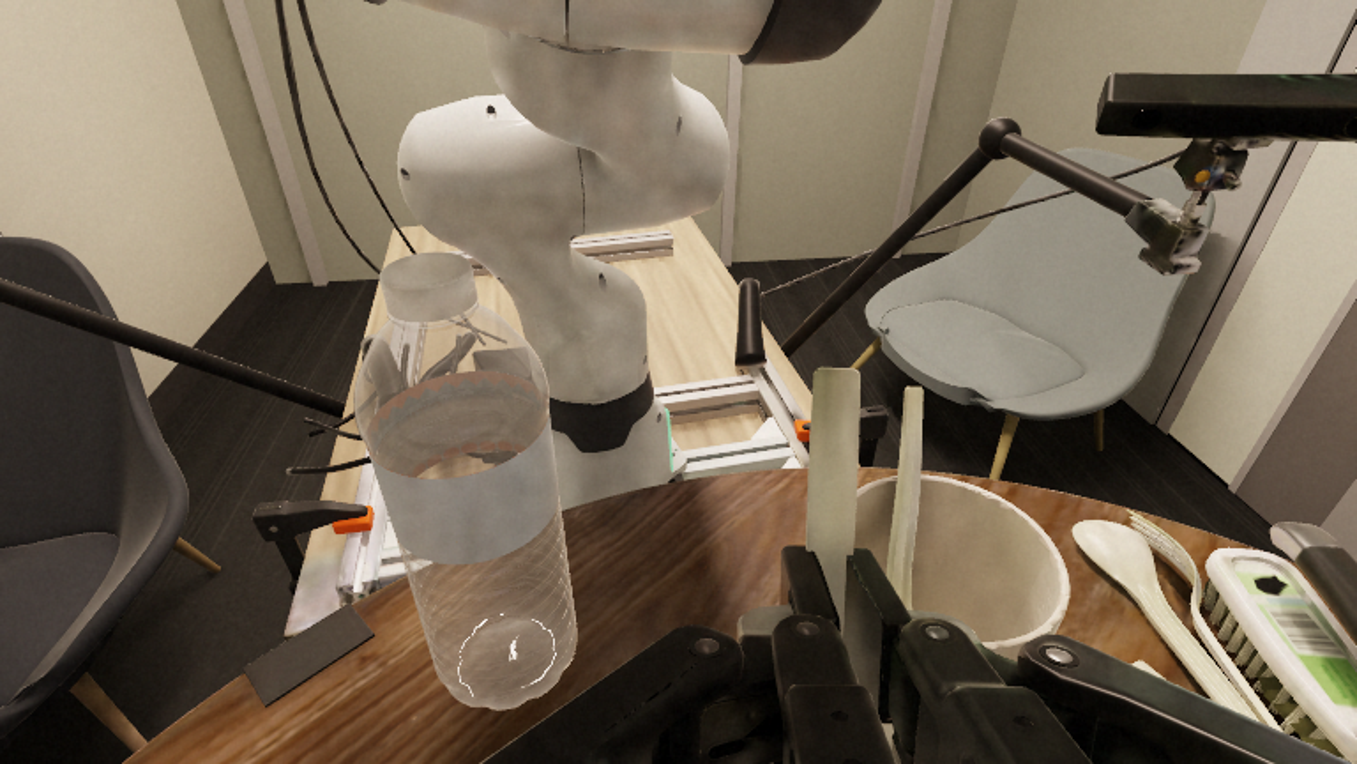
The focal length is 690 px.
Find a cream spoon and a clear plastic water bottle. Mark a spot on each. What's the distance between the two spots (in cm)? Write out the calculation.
Cream spoon: at (1098, 536), depth ~ 37.0 cm
Clear plastic water bottle: at (469, 559), depth ~ 24.2 cm
Difference across the image ~ 30.0 cm
Depth difference = 37.0 - 24.2 = 12.8 cm
Distance = sqrt(difference across the image**2 + depth difference**2) = sqrt(30.0**2 + 12.8**2) = 32.6 cm
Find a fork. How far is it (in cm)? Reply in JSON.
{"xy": [1165, 542], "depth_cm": 36.1}
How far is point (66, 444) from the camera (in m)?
1.325
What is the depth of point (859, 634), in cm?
14.6
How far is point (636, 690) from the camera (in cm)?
10.4
